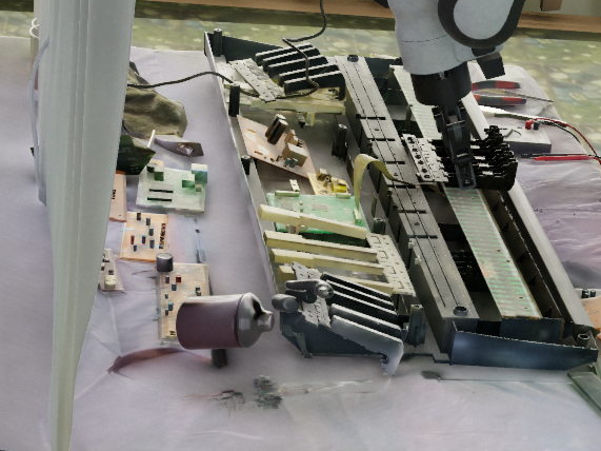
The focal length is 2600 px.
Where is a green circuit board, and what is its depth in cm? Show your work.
Pixel: (191, 185)
Endpoints: (139, 182), (205, 189)
Size in the image = √((205 - 139)² + (189 - 182)²) = 66 px
Actual size ≈ 8.6 cm
Distance = focal length · actual size / size in the image = 2600 · 8.6 / 66 = 338.8 cm
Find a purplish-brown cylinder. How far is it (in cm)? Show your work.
Pixel: (221, 325)
Endpoints: (175, 324), (274, 318)
Size in the image = √((274 - 175)² + (324 - 318)²) = 99 px
Actual size ≈ 11.1 cm
Distance = focal length · actual size / size in the image = 2600 · 11.1 / 99 = 291.5 cm
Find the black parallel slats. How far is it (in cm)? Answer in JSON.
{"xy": [360, 325], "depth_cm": 293.3}
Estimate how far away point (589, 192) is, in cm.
355.4
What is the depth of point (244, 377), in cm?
291.3
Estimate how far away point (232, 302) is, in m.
2.907
